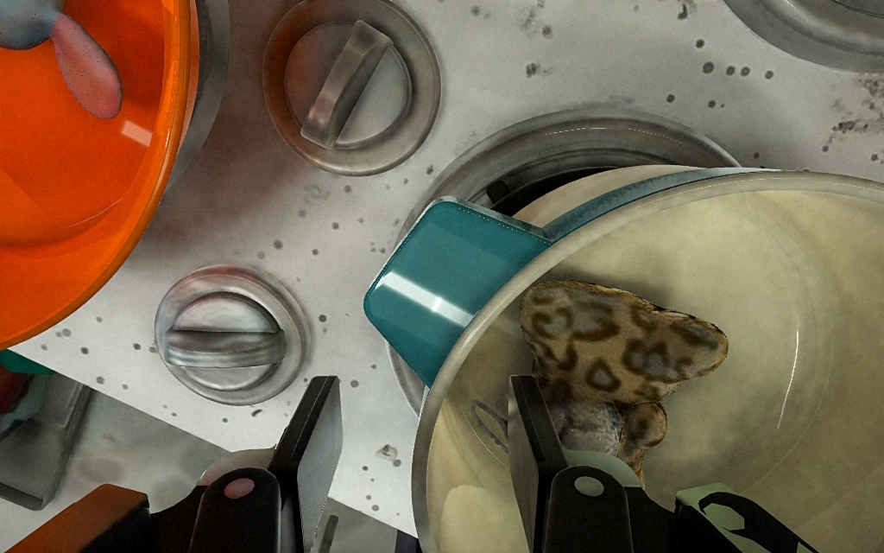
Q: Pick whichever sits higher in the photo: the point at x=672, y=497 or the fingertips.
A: The fingertips are higher in the photo.
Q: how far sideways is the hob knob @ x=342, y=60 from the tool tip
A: My estimate is 22mm to the left.
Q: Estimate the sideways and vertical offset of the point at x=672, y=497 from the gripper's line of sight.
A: 81mm to the right and 48mm down to line up with the point at x=672, y=497.
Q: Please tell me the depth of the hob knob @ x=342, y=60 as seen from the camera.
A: The camera is 127mm from the hob knob @ x=342, y=60.
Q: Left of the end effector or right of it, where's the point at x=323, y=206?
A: That's left.
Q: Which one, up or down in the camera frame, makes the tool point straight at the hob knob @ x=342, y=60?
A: Looks like up.
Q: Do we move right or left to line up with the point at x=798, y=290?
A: Right.
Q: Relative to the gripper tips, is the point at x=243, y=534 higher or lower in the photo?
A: The point at x=243, y=534 is lower in the photo.
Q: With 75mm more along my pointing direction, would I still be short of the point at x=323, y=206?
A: no
